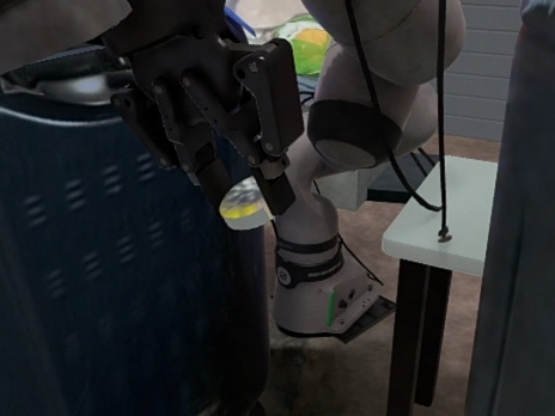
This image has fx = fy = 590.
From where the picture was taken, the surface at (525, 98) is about 23 cm away.
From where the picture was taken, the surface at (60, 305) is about 53 cm away.
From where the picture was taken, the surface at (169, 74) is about 36 cm away.
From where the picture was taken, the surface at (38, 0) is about 26 cm away.
